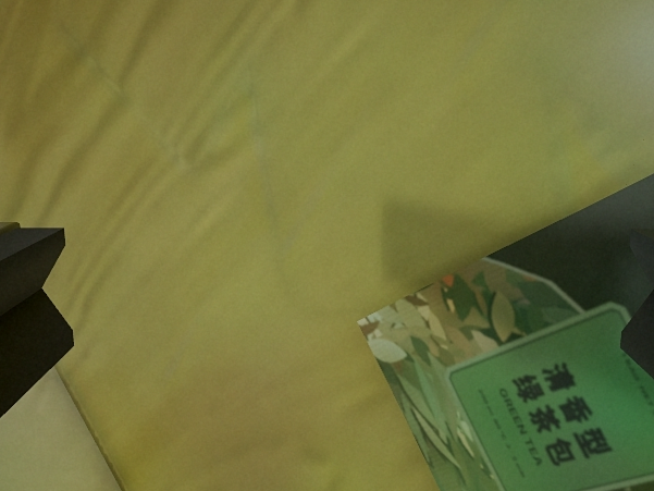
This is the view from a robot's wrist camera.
Query: How far does the camera sit from the spot at (501, 463)? In cm, please.
Result: 16.9cm
Query: Between the spot at (492, 430) and the spot at (628, 233), what's closest to the camera?
Result: the spot at (628, 233)
Query: So how far away from us is the spot at (10, 447) in this picture? In cm, please.
Result: 26.6cm
Query: Now find how far the spot at (19, 434) is from the spot at (501, 463). In cm, please.
Result: 19.2cm
Query: When you look at this photo, can you tell me which of the two, the spot at (553, 364) or the spot at (410, 372), is positioned farther away from the camera that took it?
Result: the spot at (410, 372)
Query: In this picture, how far from the camera is the spot at (19, 434)? In cm, please.
Result: 27.1cm
